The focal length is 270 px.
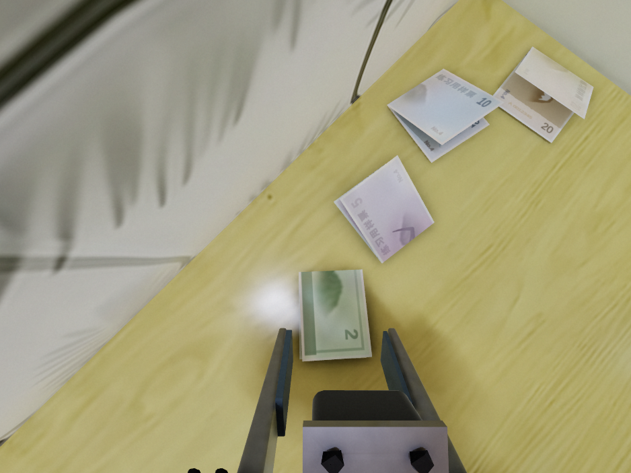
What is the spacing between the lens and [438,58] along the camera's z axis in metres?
0.261

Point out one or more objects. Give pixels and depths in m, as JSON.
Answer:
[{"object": "beige folded banknote", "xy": [537, 103], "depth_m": 0.249}, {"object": "light blue folded banknote", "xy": [440, 99], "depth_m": 0.240}, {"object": "purple folded banknote", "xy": [392, 204], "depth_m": 0.221}, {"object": "green folded banknote", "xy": [329, 301], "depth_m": 0.221}]

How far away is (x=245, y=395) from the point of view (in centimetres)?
21.7

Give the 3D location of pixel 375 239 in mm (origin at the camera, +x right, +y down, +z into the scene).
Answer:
(49, 2, 223)

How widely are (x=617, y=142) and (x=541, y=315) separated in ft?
0.576

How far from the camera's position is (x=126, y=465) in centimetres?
21.0

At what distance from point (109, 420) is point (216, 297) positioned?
12.4cm

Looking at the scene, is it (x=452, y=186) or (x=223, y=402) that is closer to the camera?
(x=223, y=402)

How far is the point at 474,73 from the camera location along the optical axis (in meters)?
0.258

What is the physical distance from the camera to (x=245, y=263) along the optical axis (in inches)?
9.16

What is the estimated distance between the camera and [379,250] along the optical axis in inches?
8.90

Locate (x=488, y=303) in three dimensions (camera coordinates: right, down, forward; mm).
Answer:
(143, 55, 225)

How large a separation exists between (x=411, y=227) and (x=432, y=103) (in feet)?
0.368

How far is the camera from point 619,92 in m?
0.253

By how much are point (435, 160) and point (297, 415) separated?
0.799 feet

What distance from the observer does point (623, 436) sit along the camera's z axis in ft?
0.684
